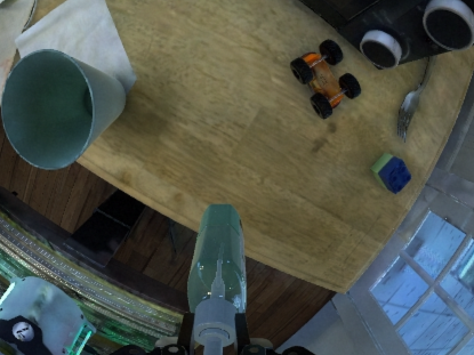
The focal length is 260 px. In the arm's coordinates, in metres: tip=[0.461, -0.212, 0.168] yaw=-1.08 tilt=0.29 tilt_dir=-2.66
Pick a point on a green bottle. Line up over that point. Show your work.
Green bottle: at (216, 224)
Where the gripper would land: (215, 262)
Gap right in the image ≈ 0.000 m
Gap up in the image ≈ 0.040 m
Image right, in the arm's axes = (cos(yaw), sin(yaw)) = (cos(-1.08), sin(-1.08)) = (0.471, -0.882)
Image up, in the arm's axes = (-sin(yaw), cos(yaw)) = (0.882, 0.471)
Move = gap right * image right + gap up * image up = 0.000 * (0.471, -0.882) + 0.040 * (0.882, 0.471) = (0.035, 0.019) m
Goal = tip + move = (0.461, -0.212) + (0.035, 0.019) = (0.496, -0.193) m
Distance to move = sqrt(0.035^2 + 0.019^2) = 0.040 m
Lined up to begin with (within 0.02 m)? 0.040 >= 0.02, so no
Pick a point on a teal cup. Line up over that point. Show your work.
Teal cup: at (47, 134)
Where the gripper would land: (215, 262)
Gap right in the image ≈ -0.153 m
Gap up in the image ≈ 0.114 m
Image right, in the arm's axes = (cos(yaw), sin(yaw)) = (cos(-1.08), sin(-1.08)) = (0.471, -0.882)
Image up, in the arm's axes = (-sin(yaw), cos(yaw)) = (0.882, 0.471)
Move = gap right * image right + gap up * image up = -0.153 * (0.471, -0.882) + 0.114 * (0.882, 0.471) = (0.028, 0.189) m
Goal = tip + move = (0.461, -0.212) + (0.028, 0.189) = (0.489, -0.023) m
Distance to move = sqrt(0.028^2 + 0.189^2) = 0.191 m
Lined up to begin with (within 0.02 m)? 0.191 >= 0.02, so no
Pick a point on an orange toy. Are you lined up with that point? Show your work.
Orange toy: at (324, 91)
Where the gripper would land: (215, 262)
Gap right in the image ≈ 0.111 m
Gap up in the image ≈ 0.148 m
Image right, in the arm's axes = (cos(yaw), sin(yaw)) = (cos(-1.08), sin(-1.08)) = (0.471, -0.882)
Image up, in the arm's axes = (-sin(yaw), cos(yaw)) = (0.882, 0.471)
Move = gap right * image right + gap up * image up = 0.111 * (0.471, -0.882) + 0.148 * (0.882, 0.471) = (0.183, -0.028) m
Goal = tip + move = (0.461, -0.212) + (0.183, -0.028) = (0.644, -0.240) m
Distance to move = sqrt(0.183^2 + (-0.028)^2) = 0.185 m
Lined up (within 0.02 m)? 0.185 >= 0.02, so no
